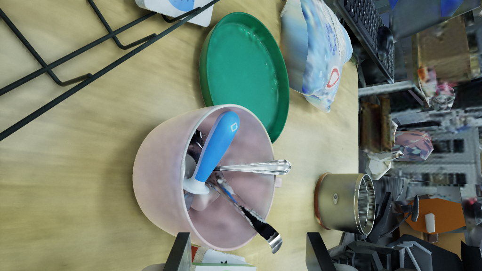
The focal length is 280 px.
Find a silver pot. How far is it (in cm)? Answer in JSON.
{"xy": [354, 206], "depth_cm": 50.4}
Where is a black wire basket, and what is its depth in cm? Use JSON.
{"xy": [4, 91], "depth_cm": 19.2}
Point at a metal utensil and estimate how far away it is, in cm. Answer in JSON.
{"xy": [236, 203], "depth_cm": 28.1}
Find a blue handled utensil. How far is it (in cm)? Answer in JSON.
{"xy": [222, 135], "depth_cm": 25.3}
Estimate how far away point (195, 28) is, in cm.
34.0
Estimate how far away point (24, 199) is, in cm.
20.2
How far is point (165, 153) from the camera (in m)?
0.216
